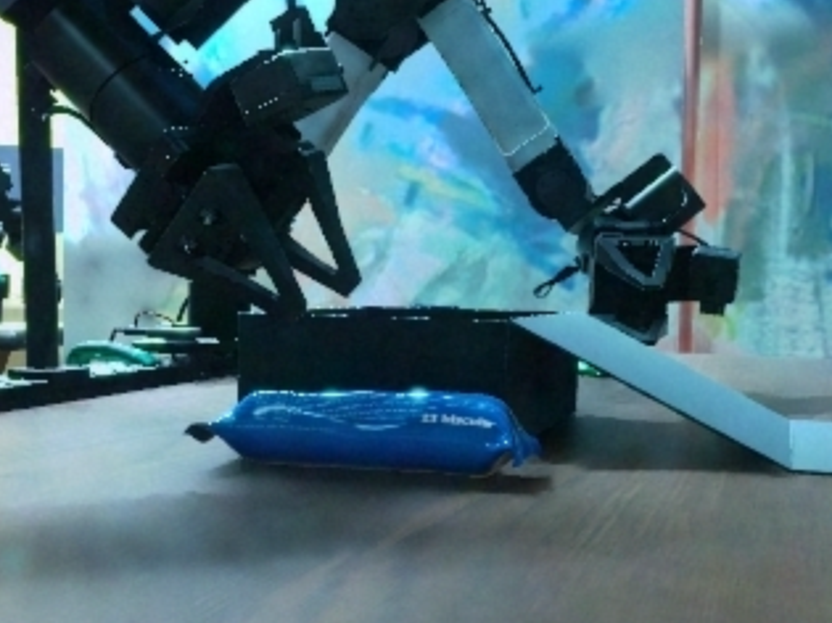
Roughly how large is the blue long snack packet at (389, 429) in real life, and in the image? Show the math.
Real span ≈ 16.3 cm
Opposite edges: (219, 419), (535, 439)
Apparent span = √((535 - 219)² + (439 - 419)²) = 317 px
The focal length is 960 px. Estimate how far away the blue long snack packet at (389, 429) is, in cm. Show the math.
Depth = focal length × real span / apparent span = 960 × 16.3 / 317 = 49.4 cm
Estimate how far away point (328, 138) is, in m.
0.957
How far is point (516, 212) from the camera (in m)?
1.712
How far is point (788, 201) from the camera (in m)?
1.596
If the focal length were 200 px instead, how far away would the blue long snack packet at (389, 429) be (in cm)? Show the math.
Depth = focal length × real span / apparent span = 200 × 16.3 / 317 = 10.3 cm
